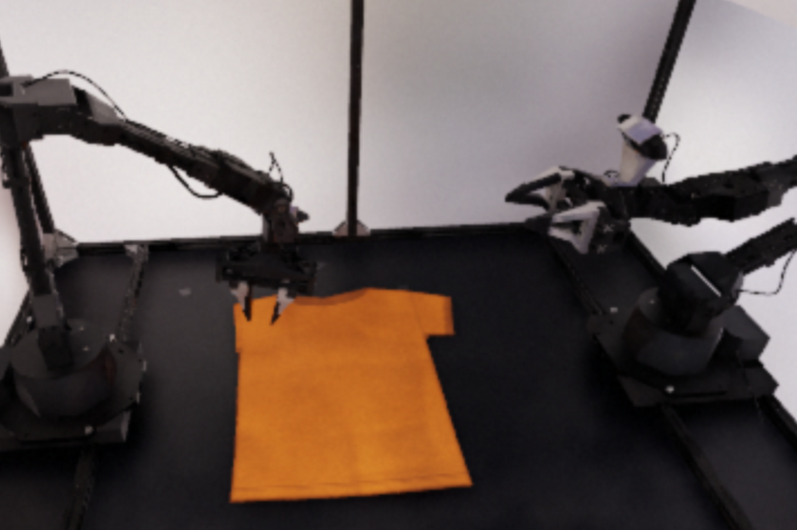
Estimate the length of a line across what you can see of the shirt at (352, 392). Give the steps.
Physical size ~ 31.3 cm
Edge pixels: (238, 401), (439, 386)
Size in pixels = sqrt((439 - 238)**2 + (401 - 386)**2) = 202 px
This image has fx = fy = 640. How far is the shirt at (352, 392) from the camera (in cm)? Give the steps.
Depth = focal length * physical size / size in pixels = 640 * 31.3 / 202 = 99.2 cm
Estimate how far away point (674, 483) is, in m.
0.872
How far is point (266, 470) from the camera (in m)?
0.875
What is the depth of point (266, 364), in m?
1.038
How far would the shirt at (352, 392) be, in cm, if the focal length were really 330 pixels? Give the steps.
Depth = focal length * physical size / size in pixels = 330 * 31.3 / 202 = 51.1 cm
